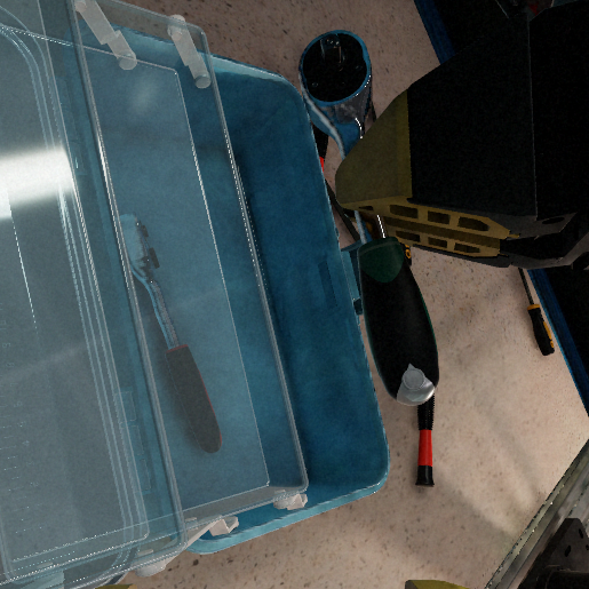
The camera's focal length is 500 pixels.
Prompt: Please report the distance between the lens and the point at (331,133). Answer in centimetres.
Response: 21.9 cm

Prompt: Which sits closer to the camera, the ratchet wrench at (391,328) or the point at (348,567), in this frame?
Response: the ratchet wrench at (391,328)

Prompt: Let me know the depth of the point at (348,301). Answer in centimetres.
Response: 32.5 cm

